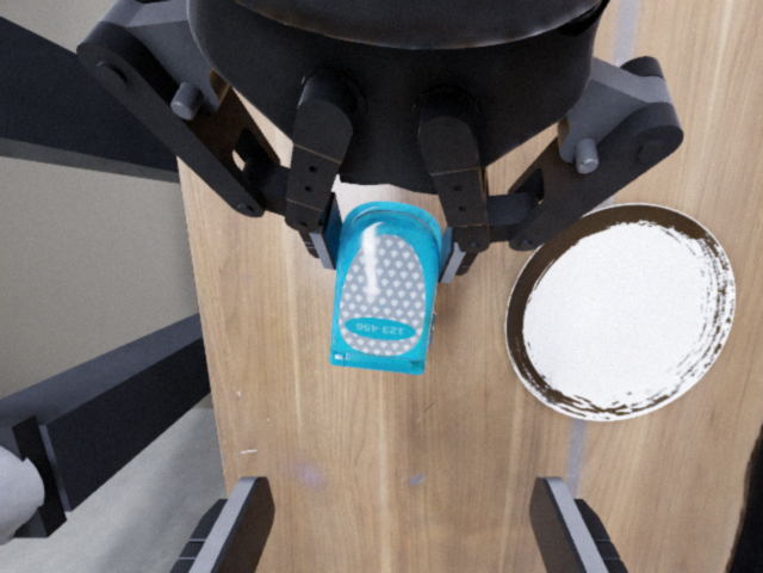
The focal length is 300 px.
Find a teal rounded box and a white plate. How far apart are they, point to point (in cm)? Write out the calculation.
Teal rounded box: pixel (382, 240), depth: about 14.2 cm
White plate: pixel (645, 338), depth: about 36.9 cm
Gap across the image: about 31.0 cm
Depth gap = 36.9 - 14.2 = 22.7 cm
Straight-line distance = sqrt(gap across the image^2 + depth gap^2) = sqrt(31.0^2 + 22.7^2) = 38.4 cm
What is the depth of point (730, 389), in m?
0.387
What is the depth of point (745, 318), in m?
0.367
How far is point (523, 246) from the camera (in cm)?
11.3
